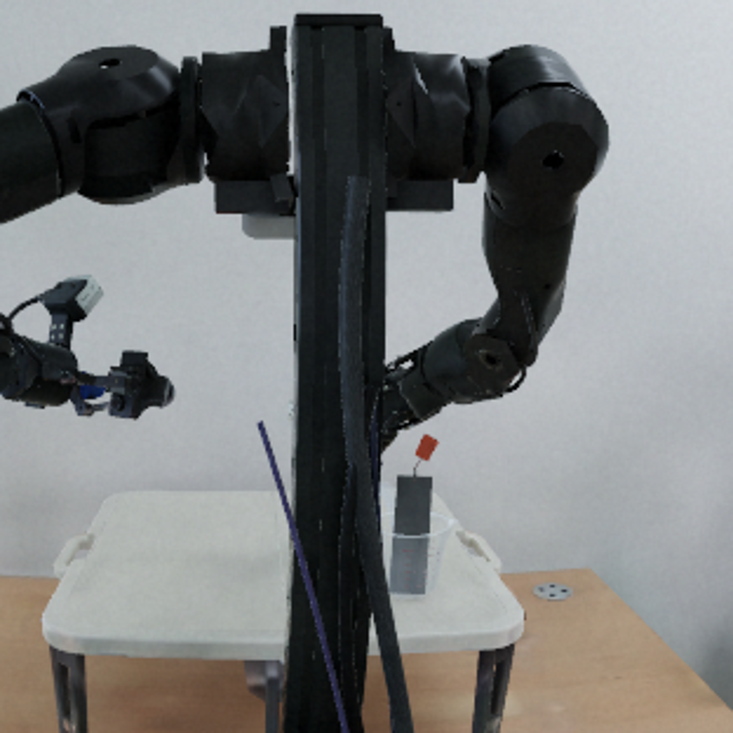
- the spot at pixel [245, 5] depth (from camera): 1.4 metres
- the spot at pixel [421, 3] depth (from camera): 1.4 metres
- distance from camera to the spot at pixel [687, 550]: 1.7 metres
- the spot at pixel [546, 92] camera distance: 0.5 metres
